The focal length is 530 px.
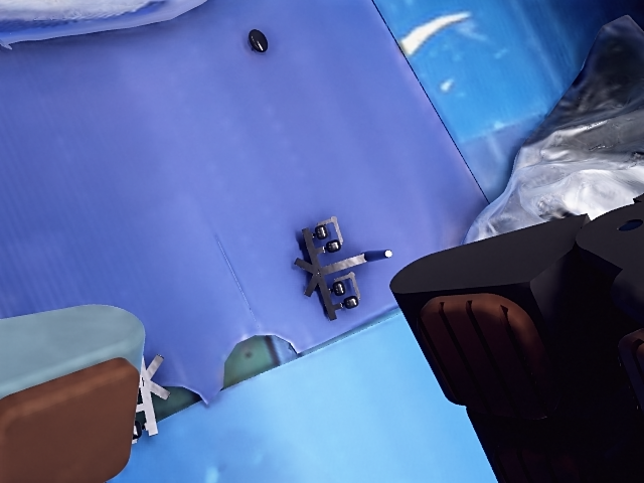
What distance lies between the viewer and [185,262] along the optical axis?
0.852ft

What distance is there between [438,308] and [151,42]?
0.269 m

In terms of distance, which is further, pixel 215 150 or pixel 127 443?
pixel 215 150

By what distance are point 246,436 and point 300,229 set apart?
0.105 m

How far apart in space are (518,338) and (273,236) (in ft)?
0.720

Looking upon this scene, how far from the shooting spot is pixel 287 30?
0.305 meters

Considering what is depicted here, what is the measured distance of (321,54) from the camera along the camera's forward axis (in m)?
0.307

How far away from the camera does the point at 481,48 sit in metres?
0.338

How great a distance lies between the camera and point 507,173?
0.320 metres

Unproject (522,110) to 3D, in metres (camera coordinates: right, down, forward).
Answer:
(0.128, -0.083, 0.334)

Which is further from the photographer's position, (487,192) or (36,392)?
(487,192)

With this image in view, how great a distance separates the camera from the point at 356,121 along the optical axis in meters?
0.301

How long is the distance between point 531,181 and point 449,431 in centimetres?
13.4

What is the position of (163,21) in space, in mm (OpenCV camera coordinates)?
(-87, -120, 288)

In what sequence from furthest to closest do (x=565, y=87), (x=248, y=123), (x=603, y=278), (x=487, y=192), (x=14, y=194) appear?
1. (x=565, y=87)
2. (x=487, y=192)
3. (x=248, y=123)
4. (x=14, y=194)
5. (x=603, y=278)

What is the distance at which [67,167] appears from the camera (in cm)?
25.7

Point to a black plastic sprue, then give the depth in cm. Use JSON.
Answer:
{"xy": [361, 259], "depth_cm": 26.8}

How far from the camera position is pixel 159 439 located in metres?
0.241
